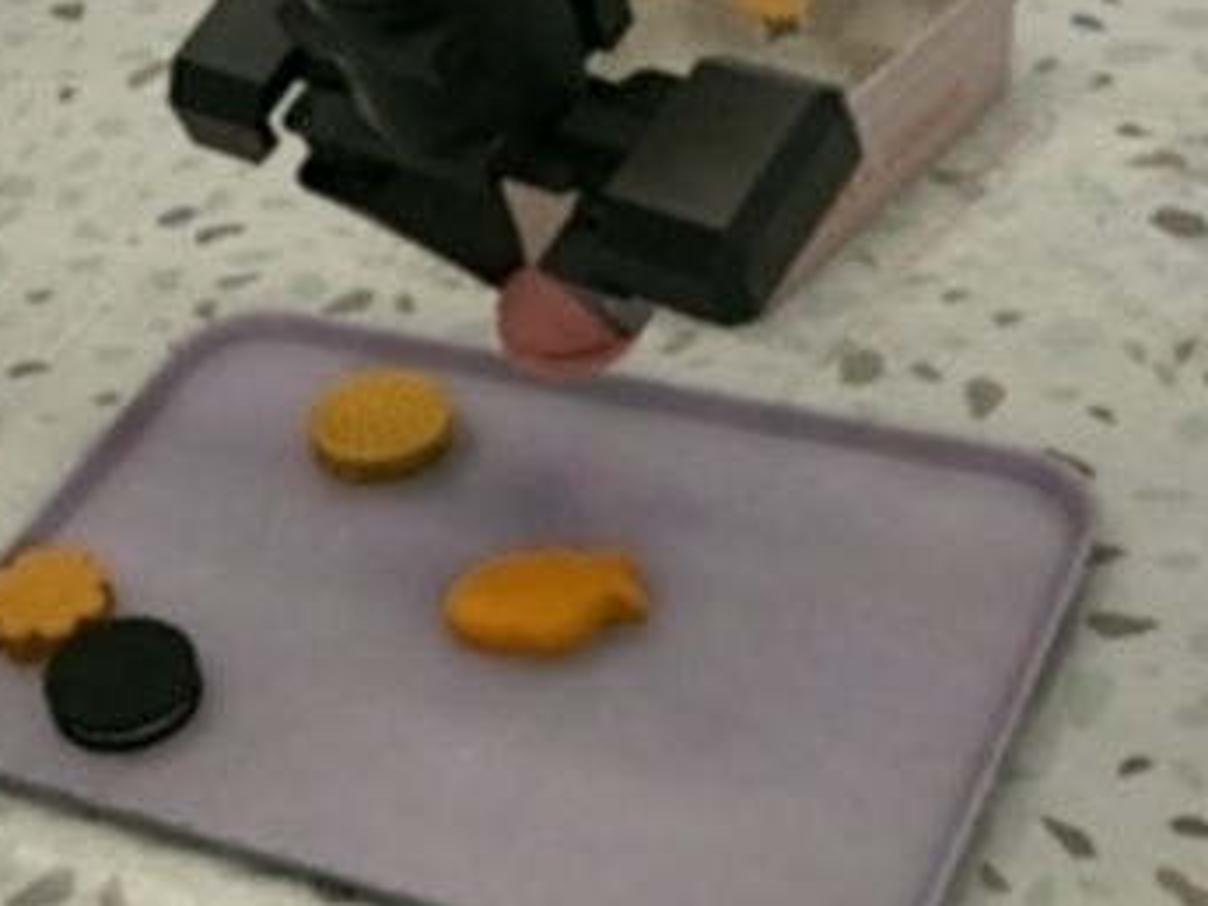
### I'd like the distance from the camera to the purple tray at (887, 582). I need it in inches. Reply in plain English.
About 26.8 inches.

### Planning a pinch grasp: is the black round cookie at (106, 683) narrower than the 3 inches finger gap?
yes

### How much distance separates the camera from the black round cookie at (106, 683), in inches? Reply in plain English.
Looks like 27.0 inches.

### How far off is the round cookie at (383, 425) from whoever took this picture, in inches? Reply in plain English.
It's 29.7 inches away.

